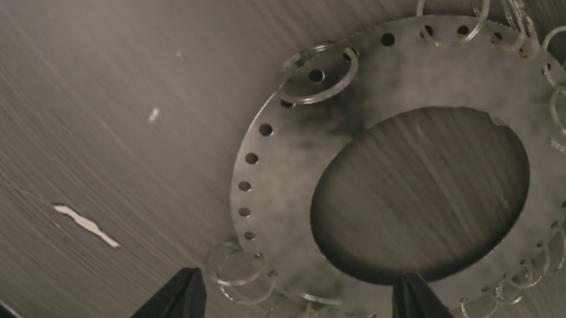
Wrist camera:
The forward distance from the fingertips along the tool axis to the flat metal ring at pixel (x=292, y=245) is 0.034 m.
With respect to the gripper tips, the lateral displacement of the flat metal ring at pixel (x=292, y=245) is 0.004 m to the left.
